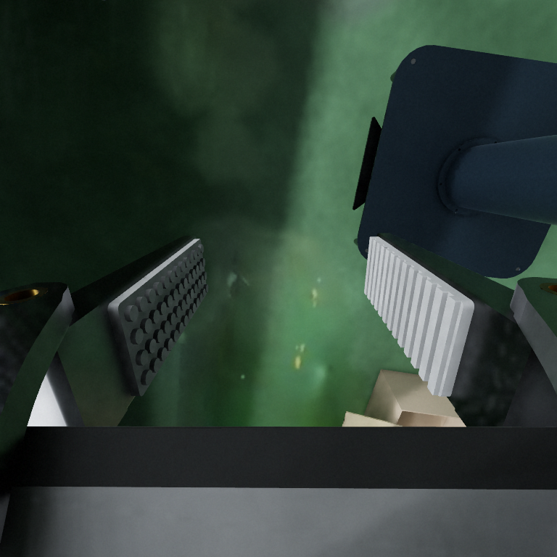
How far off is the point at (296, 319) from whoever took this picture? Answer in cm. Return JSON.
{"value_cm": 117.8}
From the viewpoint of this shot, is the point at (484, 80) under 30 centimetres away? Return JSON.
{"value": false}
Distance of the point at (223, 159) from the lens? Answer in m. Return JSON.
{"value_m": 0.956}
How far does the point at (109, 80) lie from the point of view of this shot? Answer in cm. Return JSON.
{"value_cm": 87.7}
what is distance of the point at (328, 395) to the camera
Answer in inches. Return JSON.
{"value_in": 52.2}
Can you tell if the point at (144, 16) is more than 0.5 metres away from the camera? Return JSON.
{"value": true}
